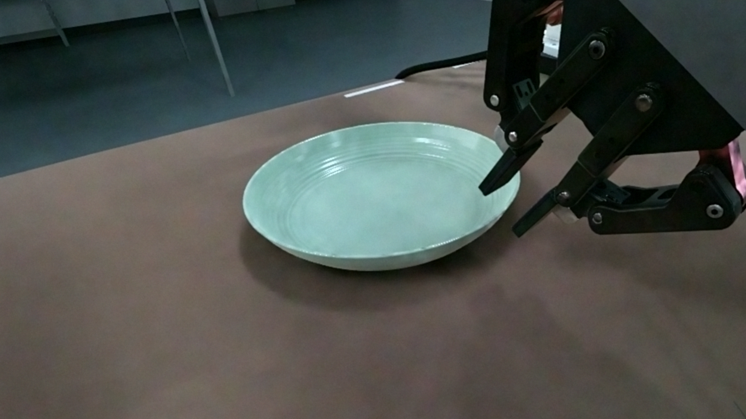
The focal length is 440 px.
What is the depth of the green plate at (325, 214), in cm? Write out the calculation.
Real size ≈ 19.5 cm
Edge pixels: (244, 212), (520, 181)
Size in the image = √((520 - 244)² + (212 - 181)²) = 278 px
Depth = focal length × real size / size in the image = 440 × 19.5 / 278 = 30.9 cm
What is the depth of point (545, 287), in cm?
26.6
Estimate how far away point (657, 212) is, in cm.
17.5
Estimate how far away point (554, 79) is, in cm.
17.5
